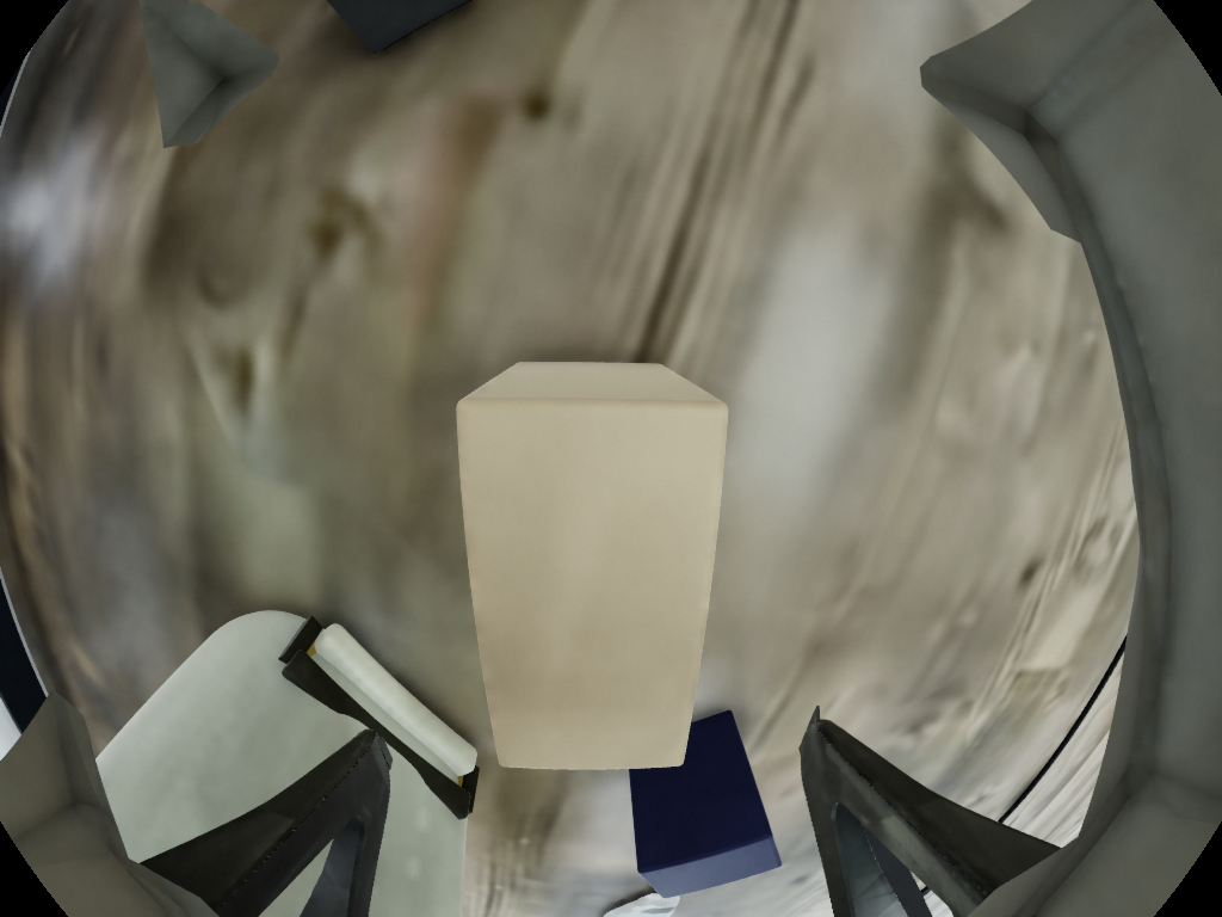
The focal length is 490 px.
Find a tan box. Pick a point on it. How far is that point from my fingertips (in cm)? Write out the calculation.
Where the fingertips would meet: at (596, 760), depth ≈ 8.9 cm
Tan box: at (647, 449), depth ≈ 10.1 cm
Forward = object depth - fingertip depth = 10.1 - 8.9 = 1.2 cm
Right of the fingertips ≈ 1.1 cm
Down from the fingertips ≈ -6.5 cm
Distance = √(forward² + right² + down²) = √(1.2² + 1.1² + (-6.5)²) = 6.7 cm
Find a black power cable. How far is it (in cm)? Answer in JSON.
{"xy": [1099, 688], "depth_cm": 27.9}
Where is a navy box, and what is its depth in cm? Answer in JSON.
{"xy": [684, 818], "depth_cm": 18.0}
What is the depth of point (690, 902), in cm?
31.5
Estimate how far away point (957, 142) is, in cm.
16.0
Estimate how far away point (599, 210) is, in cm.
16.9
